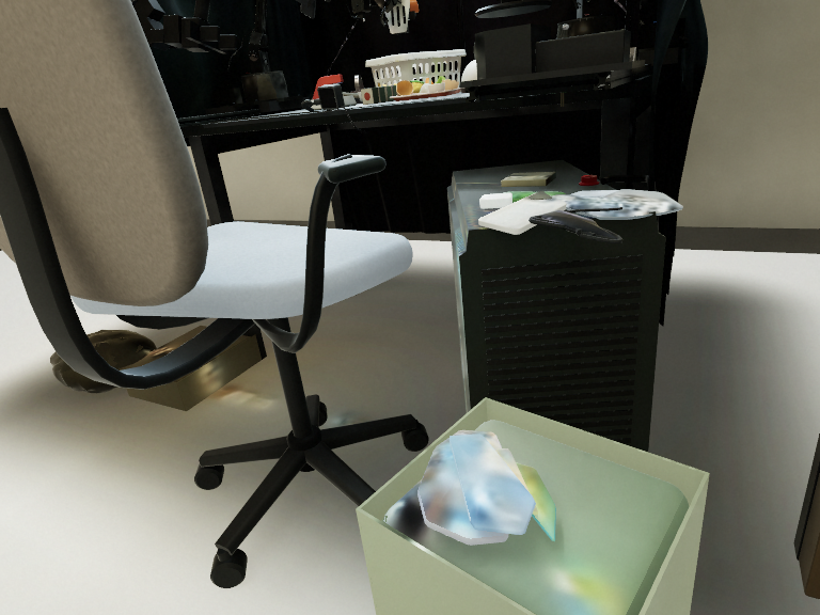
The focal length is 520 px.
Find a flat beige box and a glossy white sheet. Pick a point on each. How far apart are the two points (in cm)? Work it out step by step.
Flat beige box: at (538, 179), depth ≈ 92.7 cm
Glossy white sheet: at (641, 200), depth ≈ 72.9 cm
Offset in the image plane ≈ 12.2 cm
Depth offset = 92.7 − 72.9 = 19.8 cm
Total distance = √(offset in the image plane² + depth offset²) = √(12.2² + 19.8²) = 23.3 cm
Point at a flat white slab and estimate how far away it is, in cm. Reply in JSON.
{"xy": [518, 211], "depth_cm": 72.9}
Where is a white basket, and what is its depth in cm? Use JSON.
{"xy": [422, 58], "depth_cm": 147.4}
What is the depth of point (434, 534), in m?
0.567
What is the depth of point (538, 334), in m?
0.766
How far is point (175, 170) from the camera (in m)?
0.515
